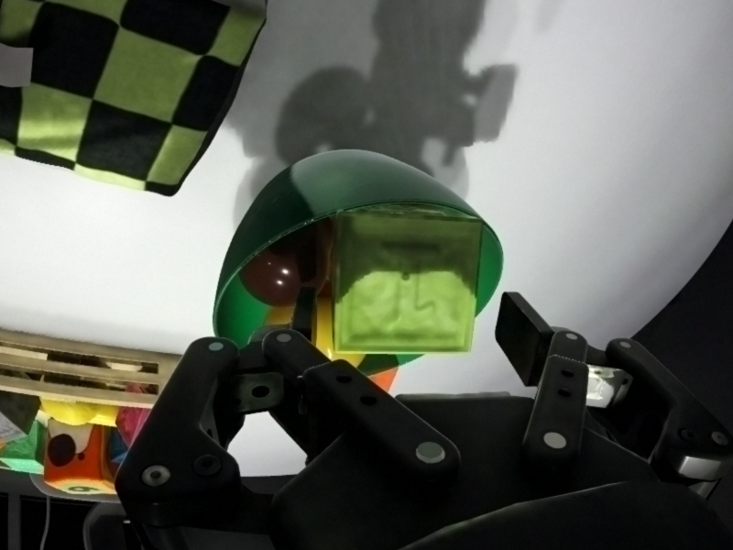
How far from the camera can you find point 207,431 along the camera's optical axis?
0.295 ft

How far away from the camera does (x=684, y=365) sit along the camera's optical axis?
2.285ft

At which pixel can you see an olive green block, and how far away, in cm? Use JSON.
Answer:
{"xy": [389, 268], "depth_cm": 15.1}

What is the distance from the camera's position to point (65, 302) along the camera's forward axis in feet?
0.848

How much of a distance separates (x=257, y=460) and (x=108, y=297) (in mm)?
484

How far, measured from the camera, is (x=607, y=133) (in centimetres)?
27.4

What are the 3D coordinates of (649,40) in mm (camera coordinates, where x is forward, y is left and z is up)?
(214, -197, 159)

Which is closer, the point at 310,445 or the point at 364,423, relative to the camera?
the point at 364,423

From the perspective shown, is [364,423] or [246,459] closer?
[364,423]

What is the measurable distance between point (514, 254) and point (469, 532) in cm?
35.0

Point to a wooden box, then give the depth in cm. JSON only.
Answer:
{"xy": [116, 367], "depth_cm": 33.0}

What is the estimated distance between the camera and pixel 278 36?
0.171 meters

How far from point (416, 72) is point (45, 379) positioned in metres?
0.348

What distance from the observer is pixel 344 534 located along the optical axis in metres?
0.060

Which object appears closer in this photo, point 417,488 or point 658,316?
point 417,488

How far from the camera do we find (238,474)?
0.069 metres

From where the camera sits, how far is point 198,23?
0.091 m

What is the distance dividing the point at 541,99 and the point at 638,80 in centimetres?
9.0

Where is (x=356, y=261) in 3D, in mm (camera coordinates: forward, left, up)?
(150, 3, 5)
